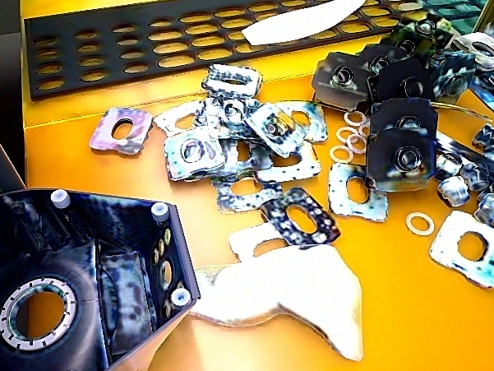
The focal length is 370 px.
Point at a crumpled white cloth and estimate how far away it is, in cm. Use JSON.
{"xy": [278, 280], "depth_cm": 21.5}
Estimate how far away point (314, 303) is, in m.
0.213
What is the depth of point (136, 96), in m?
0.331
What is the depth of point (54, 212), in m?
0.218
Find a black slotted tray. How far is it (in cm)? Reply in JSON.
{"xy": [62, 34], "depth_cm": 37.6}
